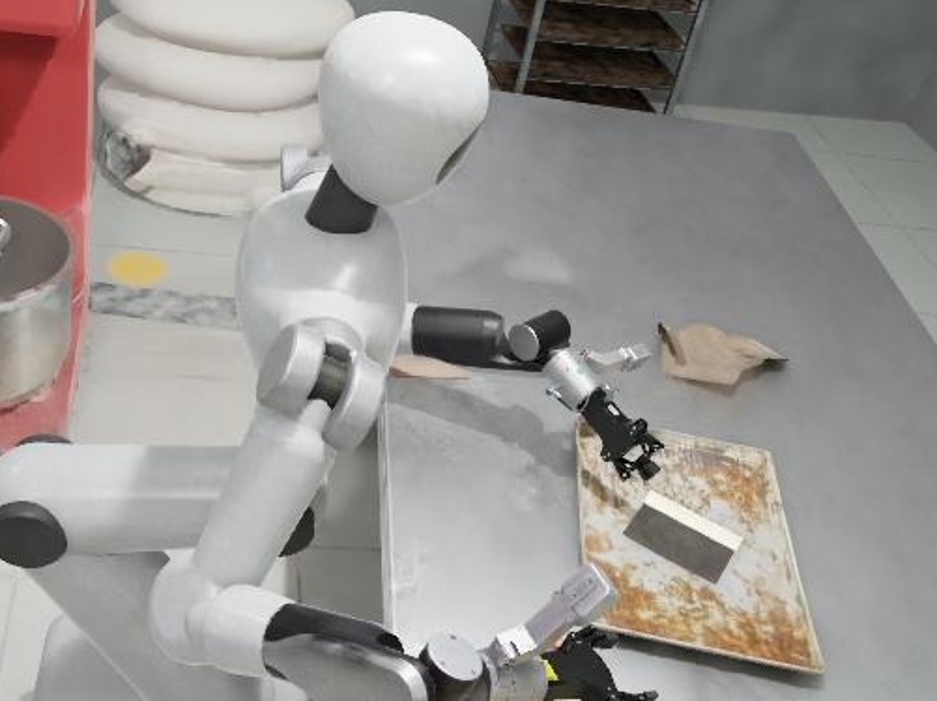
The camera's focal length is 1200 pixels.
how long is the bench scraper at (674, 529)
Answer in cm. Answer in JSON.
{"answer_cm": 15}

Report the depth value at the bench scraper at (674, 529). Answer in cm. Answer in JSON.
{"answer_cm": 176}

